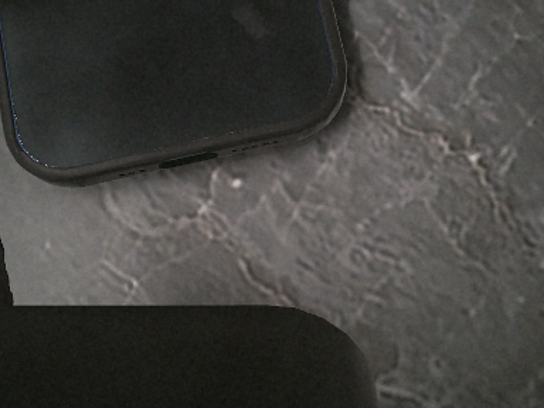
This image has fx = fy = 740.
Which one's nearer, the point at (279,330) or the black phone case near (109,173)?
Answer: The point at (279,330) is closest.
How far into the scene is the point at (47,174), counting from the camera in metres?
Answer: Approximately 0.156 m.
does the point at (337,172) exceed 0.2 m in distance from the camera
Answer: no
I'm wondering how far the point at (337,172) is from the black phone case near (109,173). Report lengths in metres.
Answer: About 0.049 m apart.
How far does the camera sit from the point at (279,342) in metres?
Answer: 0.033 m from the camera.
